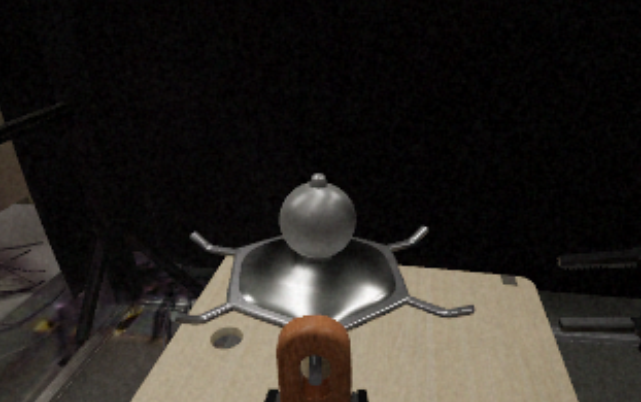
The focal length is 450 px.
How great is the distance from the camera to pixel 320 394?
0.152 meters

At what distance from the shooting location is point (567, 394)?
0.598m

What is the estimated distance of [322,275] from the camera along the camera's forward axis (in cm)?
18.3

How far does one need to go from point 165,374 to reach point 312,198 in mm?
579

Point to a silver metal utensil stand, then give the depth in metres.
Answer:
[266, 289], 0.179 metres

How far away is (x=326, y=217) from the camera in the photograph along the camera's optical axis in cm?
17.3

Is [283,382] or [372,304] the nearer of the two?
[283,382]

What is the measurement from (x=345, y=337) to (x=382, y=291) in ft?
0.144

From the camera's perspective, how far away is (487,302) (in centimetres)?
78.0

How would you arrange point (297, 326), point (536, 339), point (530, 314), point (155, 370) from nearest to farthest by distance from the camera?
point (297, 326), point (155, 370), point (536, 339), point (530, 314)

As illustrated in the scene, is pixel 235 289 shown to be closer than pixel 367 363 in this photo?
Yes

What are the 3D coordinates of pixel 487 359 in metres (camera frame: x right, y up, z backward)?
(0.253, -0.242, -0.659)

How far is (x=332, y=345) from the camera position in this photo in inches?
5.51

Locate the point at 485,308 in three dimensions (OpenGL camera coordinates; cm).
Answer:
(28.8, -19.0, -76.5)

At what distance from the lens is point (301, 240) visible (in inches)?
6.91

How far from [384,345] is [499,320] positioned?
0.684 ft

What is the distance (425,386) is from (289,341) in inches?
21.57

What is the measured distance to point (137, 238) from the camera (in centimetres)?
176.9
